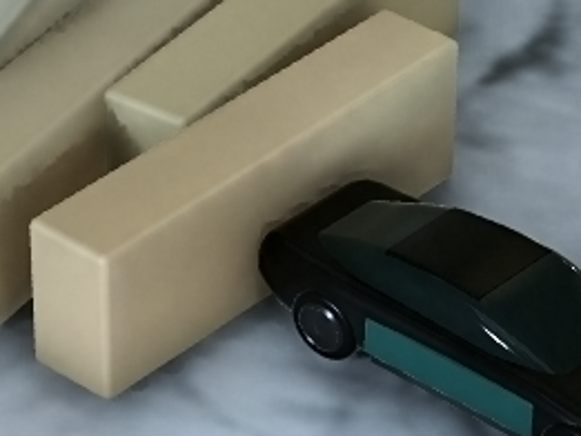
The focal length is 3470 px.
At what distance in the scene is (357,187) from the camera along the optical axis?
481mm

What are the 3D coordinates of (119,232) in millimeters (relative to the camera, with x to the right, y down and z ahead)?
(-22, 2, 455)

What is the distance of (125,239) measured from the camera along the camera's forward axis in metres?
0.454

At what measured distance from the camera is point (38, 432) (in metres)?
0.458

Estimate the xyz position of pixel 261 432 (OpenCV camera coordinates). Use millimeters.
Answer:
(-4, 28, 459)

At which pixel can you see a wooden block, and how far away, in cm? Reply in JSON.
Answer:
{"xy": [199, 214], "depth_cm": 46.2}

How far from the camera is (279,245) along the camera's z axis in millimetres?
470

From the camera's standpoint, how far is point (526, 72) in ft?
1.748

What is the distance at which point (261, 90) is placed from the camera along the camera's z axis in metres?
0.484

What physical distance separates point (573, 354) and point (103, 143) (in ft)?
0.256

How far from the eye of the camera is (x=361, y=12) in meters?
0.510

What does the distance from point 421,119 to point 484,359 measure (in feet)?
0.181

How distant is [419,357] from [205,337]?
0.112 ft

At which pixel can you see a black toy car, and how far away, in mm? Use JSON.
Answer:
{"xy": [497, 294], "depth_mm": 453}

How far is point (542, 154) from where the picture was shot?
20.23 inches
